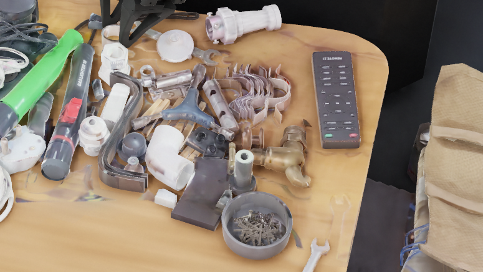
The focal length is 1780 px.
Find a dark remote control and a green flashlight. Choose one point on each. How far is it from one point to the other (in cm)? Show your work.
Dark remote control: at (341, 128), depth ≈ 200.0 cm
Green flashlight: at (43, 75), depth ≈ 201.6 cm
Gap in the image plane ≈ 34.3 cm
Depth gap = 201.6 − 200.0 = 1.6 cm
Straight-line distance = √(gap in the image plane² + depth gap²) = √(34.3² + 1.6²) = 34.3 cm
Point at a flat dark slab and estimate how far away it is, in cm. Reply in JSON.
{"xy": [215, 171], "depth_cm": 195.8}
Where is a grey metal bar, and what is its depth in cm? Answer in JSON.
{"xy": [228, 120], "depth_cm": 199.9}
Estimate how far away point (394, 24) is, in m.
2.22
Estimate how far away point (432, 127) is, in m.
2.15
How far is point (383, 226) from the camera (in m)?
2.17
